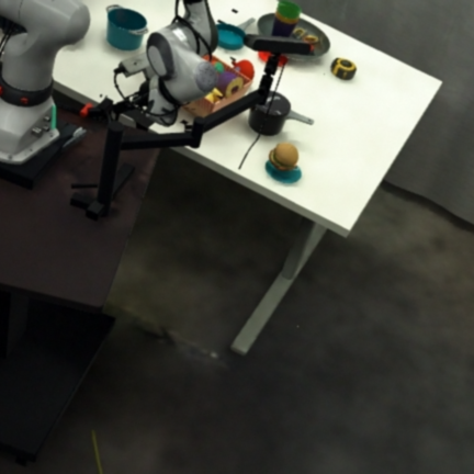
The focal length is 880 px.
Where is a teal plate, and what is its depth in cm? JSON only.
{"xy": [291, 177], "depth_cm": 239.7}
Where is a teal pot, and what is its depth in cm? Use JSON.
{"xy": [127, 23], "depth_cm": 262.4}
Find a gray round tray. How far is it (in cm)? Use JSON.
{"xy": [320, 48], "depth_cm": 288.8}
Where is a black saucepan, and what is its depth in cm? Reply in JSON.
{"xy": [270, 125], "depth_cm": 245.5}
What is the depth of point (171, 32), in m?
1.982
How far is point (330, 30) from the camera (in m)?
3.015
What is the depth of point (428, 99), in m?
2.891
